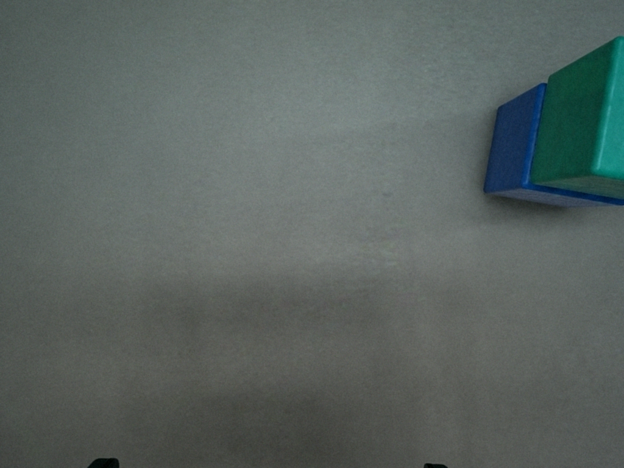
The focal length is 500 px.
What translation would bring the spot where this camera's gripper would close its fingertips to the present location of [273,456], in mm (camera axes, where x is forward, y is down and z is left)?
(129, 52, 10)

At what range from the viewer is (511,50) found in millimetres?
276

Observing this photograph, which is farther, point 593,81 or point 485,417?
point 485,417

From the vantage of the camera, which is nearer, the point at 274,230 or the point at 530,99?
the point at 530,99

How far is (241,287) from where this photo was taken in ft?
0.910

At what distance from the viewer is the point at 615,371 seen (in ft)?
0.929

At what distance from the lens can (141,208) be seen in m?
0.275

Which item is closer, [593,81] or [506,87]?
[593,81]

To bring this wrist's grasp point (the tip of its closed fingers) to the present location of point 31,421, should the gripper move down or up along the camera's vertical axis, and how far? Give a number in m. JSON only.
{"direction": "down", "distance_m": 0.031}

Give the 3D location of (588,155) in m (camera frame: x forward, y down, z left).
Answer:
(0.180, -0.028, -0.100)

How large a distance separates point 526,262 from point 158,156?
0.696ft

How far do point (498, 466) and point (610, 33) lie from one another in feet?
0.818

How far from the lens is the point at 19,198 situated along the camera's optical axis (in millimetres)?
273

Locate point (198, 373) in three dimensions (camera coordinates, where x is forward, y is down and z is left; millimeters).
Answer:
(279, 77, 63)

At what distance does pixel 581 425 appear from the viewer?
0.284m

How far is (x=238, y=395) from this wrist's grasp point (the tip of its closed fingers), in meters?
0.131

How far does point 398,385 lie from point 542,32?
21.0 cm

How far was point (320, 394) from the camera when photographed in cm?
28.0

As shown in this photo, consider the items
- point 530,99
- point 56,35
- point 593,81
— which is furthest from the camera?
point 56,35

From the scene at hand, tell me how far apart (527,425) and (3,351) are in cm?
29.5

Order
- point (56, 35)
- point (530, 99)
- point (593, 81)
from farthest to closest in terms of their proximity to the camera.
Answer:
point (56, 35)
point (530, 99)
point (593, 81)

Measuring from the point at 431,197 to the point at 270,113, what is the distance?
0.328 ft

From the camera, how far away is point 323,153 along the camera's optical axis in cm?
27.6

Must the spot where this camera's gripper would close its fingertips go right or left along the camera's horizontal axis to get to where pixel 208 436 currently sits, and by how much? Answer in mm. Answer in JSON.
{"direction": "left", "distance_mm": 46}

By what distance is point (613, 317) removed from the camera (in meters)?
0.282

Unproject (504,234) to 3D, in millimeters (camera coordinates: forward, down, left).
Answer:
(279, 0, -107)

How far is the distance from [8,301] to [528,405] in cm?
29.5
